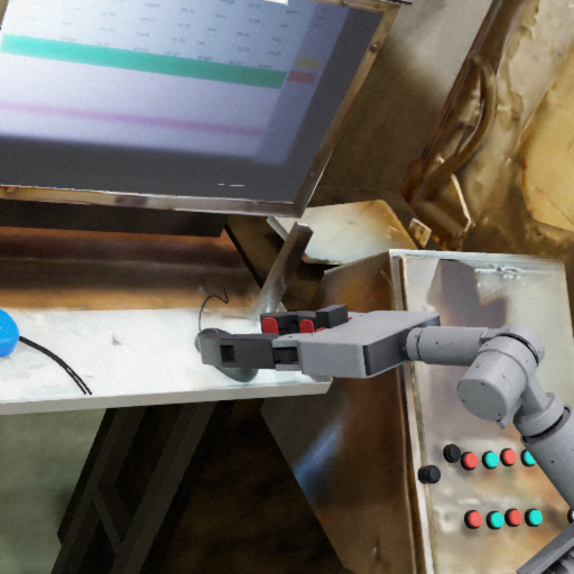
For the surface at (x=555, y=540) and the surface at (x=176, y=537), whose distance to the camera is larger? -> The surface at (x=176, y=537) is the more distant one.
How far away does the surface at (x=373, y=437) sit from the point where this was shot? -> That's 1.99 m.
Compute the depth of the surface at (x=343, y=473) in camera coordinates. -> The surface at (x=343, y=473) sits about 2.05 m away.
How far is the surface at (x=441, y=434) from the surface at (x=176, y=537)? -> About 0.69 m apart.
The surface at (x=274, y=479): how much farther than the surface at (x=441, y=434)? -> I'd say 0.50 m.
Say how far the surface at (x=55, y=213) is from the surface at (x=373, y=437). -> I'd say 0.58 m.
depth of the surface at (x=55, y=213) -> 2.00 m.
